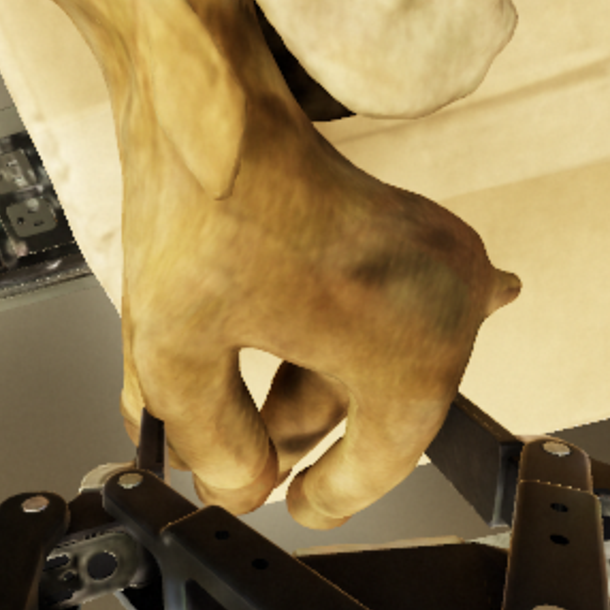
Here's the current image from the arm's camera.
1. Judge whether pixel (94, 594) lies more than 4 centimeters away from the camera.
yes
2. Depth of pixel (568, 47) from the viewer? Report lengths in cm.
21.1 centimeters
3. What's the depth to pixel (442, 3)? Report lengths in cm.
10.9 centimeters
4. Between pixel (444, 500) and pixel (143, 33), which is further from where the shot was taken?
pixel (444, 500)
